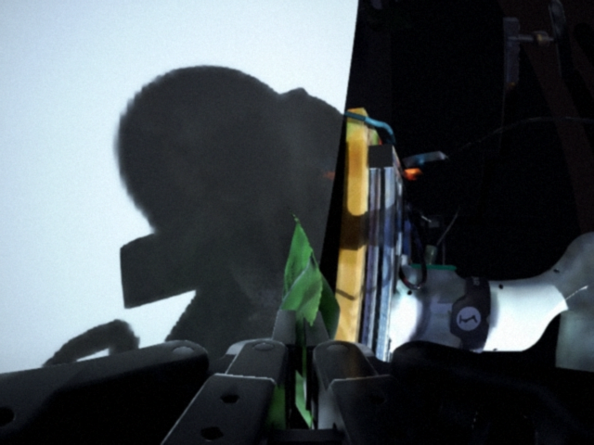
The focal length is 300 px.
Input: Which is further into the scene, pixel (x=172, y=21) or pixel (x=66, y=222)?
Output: pixel (x=172, y=21)
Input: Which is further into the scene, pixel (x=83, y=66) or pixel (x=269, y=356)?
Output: pixel (x=83, y=66)
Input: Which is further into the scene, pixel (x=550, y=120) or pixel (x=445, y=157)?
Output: pixel (x=445, y=157)
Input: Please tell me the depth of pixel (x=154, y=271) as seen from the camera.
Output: 4.8 inches
